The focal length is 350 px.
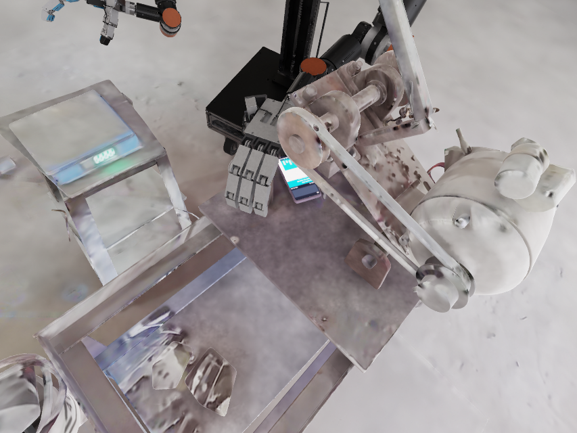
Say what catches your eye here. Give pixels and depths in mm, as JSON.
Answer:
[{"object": "digital weighing scale", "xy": [82, 130], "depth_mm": 980}]

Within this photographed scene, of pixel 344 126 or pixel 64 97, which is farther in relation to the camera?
pixel 64 97

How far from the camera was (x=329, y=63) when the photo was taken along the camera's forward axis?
3.039 ft

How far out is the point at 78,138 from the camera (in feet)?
3.17

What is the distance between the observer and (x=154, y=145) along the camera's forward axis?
1064 millimetres

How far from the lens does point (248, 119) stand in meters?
0.83

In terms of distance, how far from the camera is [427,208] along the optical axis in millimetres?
572

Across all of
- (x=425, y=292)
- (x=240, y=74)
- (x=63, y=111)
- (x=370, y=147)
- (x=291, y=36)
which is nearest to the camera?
(x=425, y=292)

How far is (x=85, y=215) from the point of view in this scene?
3.419 feet

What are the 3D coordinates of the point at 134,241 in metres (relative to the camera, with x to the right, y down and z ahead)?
(-0.658, 0.109, 1.535)

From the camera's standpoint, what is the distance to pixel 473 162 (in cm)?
60.1

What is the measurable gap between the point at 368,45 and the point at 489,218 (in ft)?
2.21

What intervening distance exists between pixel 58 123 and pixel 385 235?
2.994 feet

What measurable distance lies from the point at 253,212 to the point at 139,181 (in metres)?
0.66

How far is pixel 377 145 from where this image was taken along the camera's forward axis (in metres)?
0.73

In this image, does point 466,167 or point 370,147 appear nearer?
point 466,167

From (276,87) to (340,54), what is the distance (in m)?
0.94

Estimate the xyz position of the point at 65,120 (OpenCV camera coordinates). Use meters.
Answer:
(-0.608, -0.264, 0.989)
